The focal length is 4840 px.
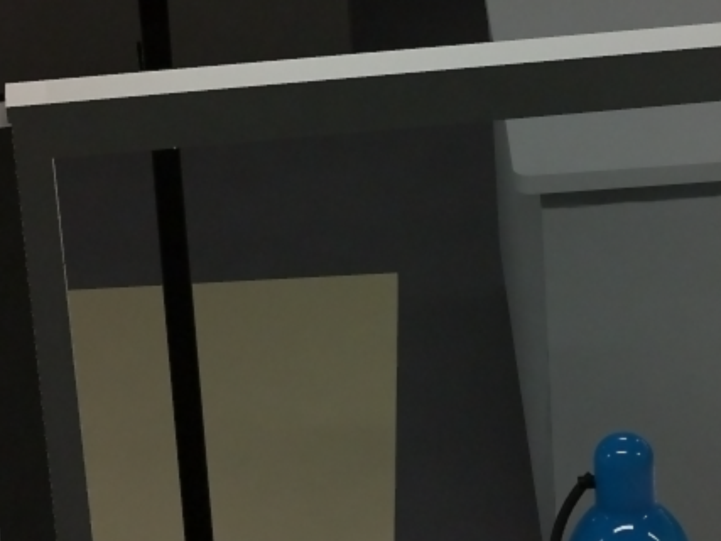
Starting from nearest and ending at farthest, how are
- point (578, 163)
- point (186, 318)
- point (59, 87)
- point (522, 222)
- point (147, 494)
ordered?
point (59, 87) < point (186, 318) < point (147, 494) < point (578, 163) < point (522, 222)

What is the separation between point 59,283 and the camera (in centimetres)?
269.4

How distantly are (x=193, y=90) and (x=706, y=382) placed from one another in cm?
296.9

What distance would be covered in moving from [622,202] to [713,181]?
0.344 ft

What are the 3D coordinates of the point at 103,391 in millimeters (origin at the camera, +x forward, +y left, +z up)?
(5119, 271, -127)

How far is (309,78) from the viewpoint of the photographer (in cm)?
265.1

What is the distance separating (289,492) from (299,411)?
0.550ft

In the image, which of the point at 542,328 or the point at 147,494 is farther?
the point at 542,328

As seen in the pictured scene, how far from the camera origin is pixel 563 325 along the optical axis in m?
5.52

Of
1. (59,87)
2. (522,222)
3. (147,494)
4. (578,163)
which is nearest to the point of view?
(59,87)

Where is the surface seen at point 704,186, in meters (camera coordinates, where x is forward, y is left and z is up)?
(5.450, -0.388, 0.094)

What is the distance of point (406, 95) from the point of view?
2.66 metres

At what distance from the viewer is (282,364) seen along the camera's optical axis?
5.15m

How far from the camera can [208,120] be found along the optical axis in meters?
2.65

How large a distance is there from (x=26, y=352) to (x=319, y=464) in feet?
7.41

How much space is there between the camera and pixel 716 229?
5475 mm

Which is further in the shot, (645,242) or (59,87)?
(645,242)

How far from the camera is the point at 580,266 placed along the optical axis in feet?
18.01

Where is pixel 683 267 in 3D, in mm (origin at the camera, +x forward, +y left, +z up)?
(5496, -366, 3)

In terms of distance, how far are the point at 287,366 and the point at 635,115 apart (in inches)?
23.92

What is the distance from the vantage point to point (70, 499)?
2.76 metres

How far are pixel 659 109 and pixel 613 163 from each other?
14.5 centimetres
